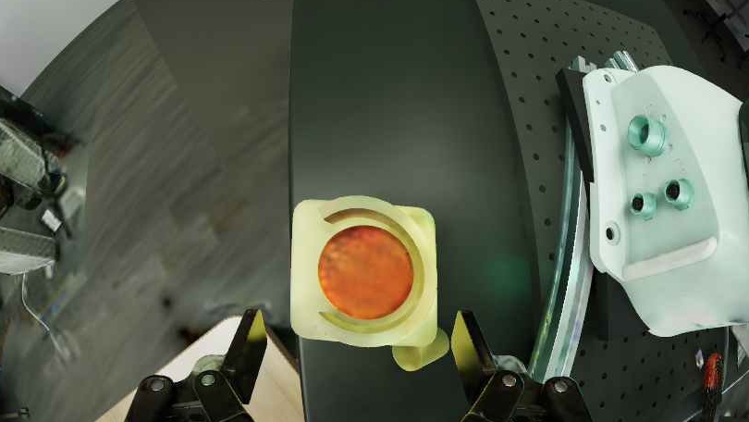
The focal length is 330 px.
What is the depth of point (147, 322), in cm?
108.7
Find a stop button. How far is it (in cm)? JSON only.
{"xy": [373, 275], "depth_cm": 13.2}
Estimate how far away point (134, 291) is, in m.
1.109
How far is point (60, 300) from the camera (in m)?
1.093
